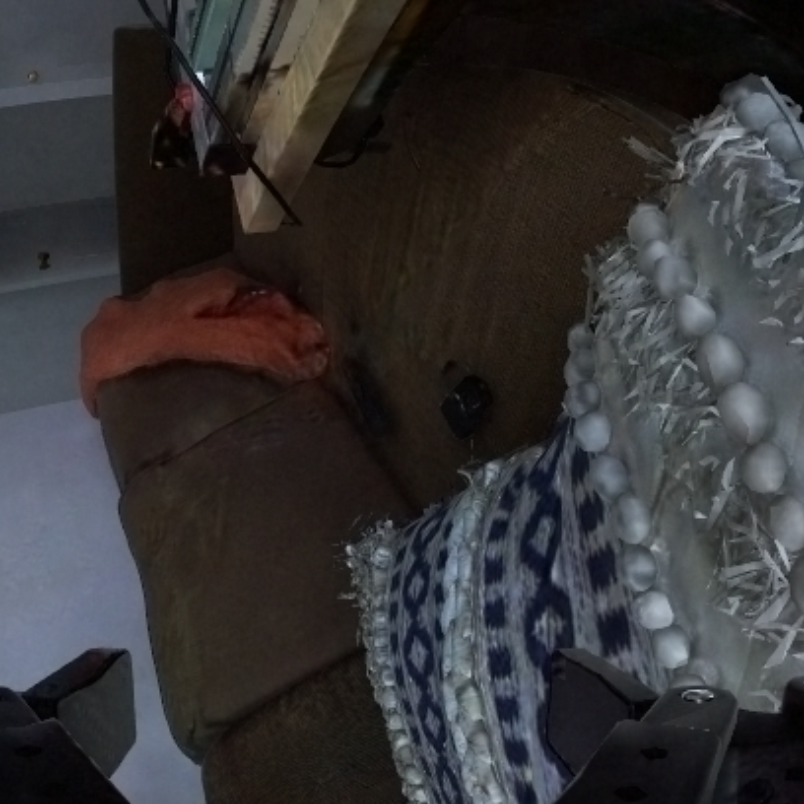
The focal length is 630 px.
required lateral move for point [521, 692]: right
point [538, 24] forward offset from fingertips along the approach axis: 7 in
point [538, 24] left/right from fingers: right 5 in
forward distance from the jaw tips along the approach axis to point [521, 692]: 5 in
